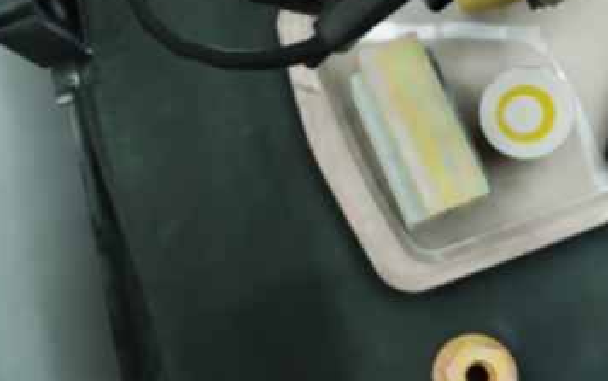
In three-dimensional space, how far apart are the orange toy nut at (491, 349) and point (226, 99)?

Approximately 0.161 m.

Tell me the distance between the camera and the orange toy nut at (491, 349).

Approximately 0.274 m.

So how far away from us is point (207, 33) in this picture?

Approximately 0.333 m.

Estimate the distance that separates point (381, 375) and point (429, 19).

Approximately 0.162 m.

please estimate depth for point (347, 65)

Approximately 0.320 m.

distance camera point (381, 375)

Approximately 0.288 m.

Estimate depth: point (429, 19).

Approximately 0.322 m.

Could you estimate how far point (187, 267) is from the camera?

Approximately 0.306 m.

